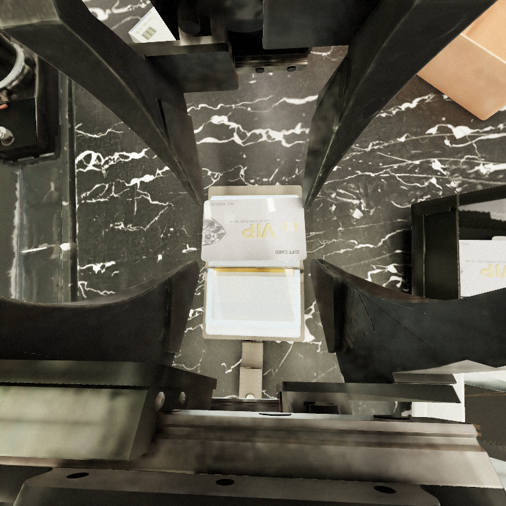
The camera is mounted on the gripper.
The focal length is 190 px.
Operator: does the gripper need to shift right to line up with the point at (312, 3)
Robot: Yes.
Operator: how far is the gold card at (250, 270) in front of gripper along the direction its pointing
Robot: The along-axis distance from the fingertips to the gold card at (250, 270) works out to 2.0 cm.
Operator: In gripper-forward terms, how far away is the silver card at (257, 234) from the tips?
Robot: The approach depth from the fingertips to the silver card at (257, 234) is about 2.2 cm.
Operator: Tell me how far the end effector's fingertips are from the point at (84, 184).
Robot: The gap between the jaw tips and the point at (84, 184) is about 24.1 cm.
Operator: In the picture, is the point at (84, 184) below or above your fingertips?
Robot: In the picture, the point at (84, 184) is above the fingertips.
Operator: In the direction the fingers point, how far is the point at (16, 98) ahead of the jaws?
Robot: Counting only the direction the gripper points, the point at (16, 98) is ahead of the jaw tips by 19.2 cm.
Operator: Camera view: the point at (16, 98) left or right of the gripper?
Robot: Relative to my fingers, the point at (16, 98) is on my left.
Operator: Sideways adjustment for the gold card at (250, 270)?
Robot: In the left-right direction, the gold card at (250, 270) is displaced from the claw by 0.5 cm to the left.
